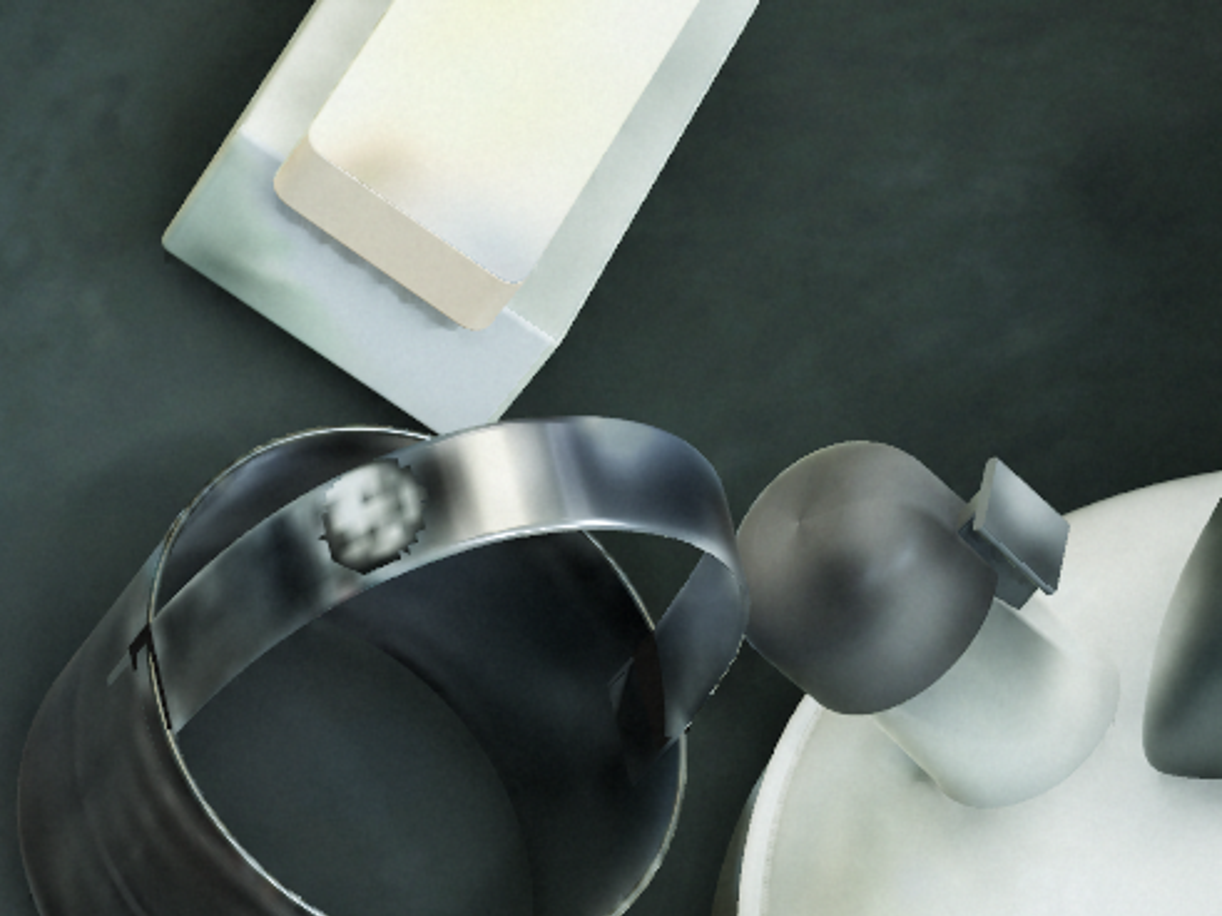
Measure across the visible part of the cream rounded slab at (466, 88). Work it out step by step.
Real span: about 2.6 cm
Edges: (373, 26), (592, 172)
Span in pixels = sqrt((592 - 373)^2 + (172 - 26)^2) = 263 px
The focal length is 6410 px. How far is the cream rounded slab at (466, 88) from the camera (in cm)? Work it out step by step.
Depth = focal length * real span / span in pixels = 6410 * 2.6 / 263 = 63.4 cm
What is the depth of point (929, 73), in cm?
70.8
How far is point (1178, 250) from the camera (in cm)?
71.0
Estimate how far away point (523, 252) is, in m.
0.625
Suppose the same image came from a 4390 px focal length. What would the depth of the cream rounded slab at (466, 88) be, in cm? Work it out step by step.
Depth = focal length * real span / span in pixels = 4390 * 2.6 / 263 = 43.4 cm
